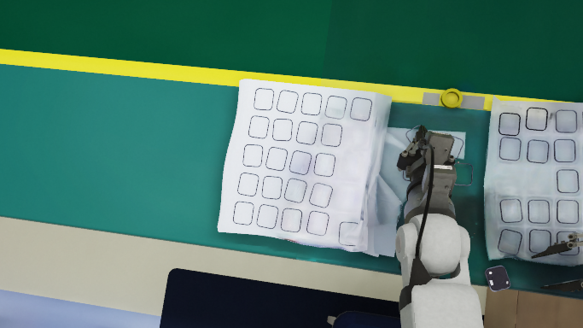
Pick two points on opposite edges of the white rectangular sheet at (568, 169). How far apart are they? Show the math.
Physical span ≈ 30.1 cm
Edges: (564, 265), (572, 102)
Apparent span = √((572 - 564)² + (265 - 102)²) = 163 px
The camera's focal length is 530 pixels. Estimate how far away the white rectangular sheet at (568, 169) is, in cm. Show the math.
Distance = focal length · physical span / apparent span = 530 · 30.1 / 163 = 97.9 cm
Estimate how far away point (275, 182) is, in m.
1.00
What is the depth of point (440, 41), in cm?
104.5
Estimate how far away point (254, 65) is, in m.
1.09
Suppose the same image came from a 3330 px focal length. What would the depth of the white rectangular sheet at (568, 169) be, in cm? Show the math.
Distance = focal length · physical span / apparent span = 3330 · 30.1 / 163 = 614.9 cm
